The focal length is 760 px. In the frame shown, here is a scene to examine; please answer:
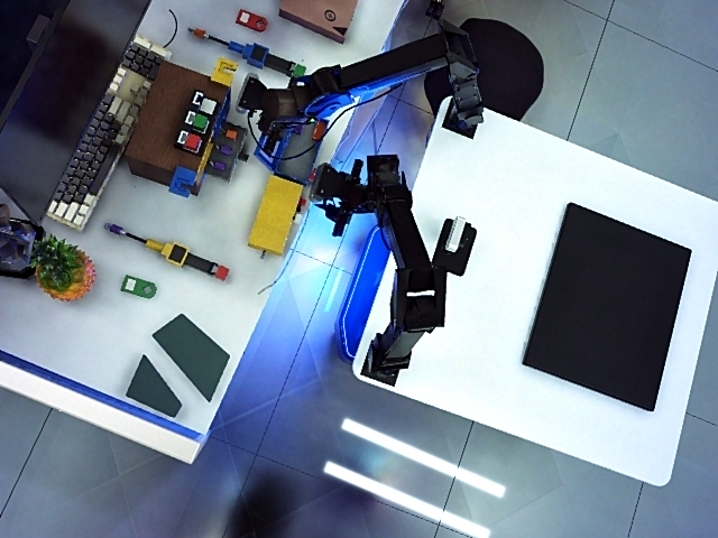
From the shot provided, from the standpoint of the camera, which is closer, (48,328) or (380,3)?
(48,328)

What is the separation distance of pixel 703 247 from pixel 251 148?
1095 mm

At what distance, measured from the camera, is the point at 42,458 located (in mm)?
2183

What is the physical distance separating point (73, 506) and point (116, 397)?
826 millimetres

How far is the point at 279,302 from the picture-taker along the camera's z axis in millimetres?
2387

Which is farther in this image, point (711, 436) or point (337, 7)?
point (711, 436)

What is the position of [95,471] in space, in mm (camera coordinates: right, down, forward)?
(-758, 583, 2201)

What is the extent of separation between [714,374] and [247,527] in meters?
1.625

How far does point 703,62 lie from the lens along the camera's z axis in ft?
9.293

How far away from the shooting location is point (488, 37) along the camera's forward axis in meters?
2.480

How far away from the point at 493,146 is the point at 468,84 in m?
0.310

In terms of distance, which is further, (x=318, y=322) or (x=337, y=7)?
(x=318, y=322)

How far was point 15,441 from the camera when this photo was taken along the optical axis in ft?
7.150

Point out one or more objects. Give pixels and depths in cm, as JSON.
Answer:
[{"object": "black rectangular slab", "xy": [610, 268], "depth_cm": 175.6}, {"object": "shelf", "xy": [171, 79], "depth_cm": 155.6}, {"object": "green tag", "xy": [136, 286], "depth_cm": 157.8}, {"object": "yellow case", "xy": [269, 224], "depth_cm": 162.3}, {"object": "monitor", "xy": [75, 86], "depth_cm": 130.5}]

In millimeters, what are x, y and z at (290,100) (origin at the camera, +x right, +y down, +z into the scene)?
(-127, -310, 1406)

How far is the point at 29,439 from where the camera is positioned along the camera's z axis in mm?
2187

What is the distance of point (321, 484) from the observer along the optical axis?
2304 mm

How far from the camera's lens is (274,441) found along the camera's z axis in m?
2.304
